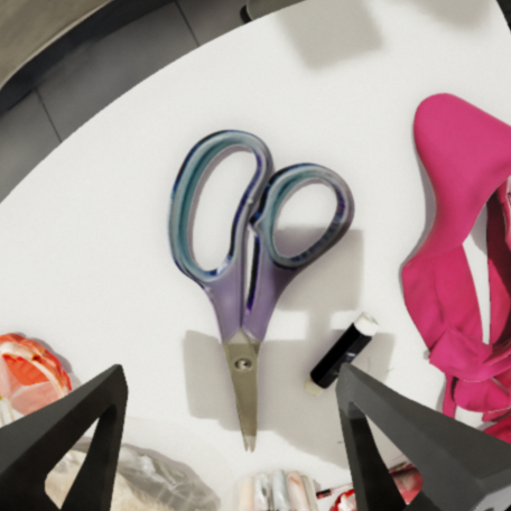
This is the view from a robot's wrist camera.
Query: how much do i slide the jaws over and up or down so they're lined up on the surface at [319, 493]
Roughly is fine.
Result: 3 inches to the right and 9 inches down
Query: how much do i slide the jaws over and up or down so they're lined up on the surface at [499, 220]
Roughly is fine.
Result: 6 inches to the right and 2 inches up
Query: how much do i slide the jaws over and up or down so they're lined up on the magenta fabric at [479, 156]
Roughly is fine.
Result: 4 inches to the right and 3 inches up
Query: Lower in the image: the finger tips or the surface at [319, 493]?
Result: the surface at [319, 493]
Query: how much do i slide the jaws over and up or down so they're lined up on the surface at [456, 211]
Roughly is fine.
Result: 4 inches to the right and 2 inches up
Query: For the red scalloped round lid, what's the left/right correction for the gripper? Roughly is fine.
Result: 5 inches to the left
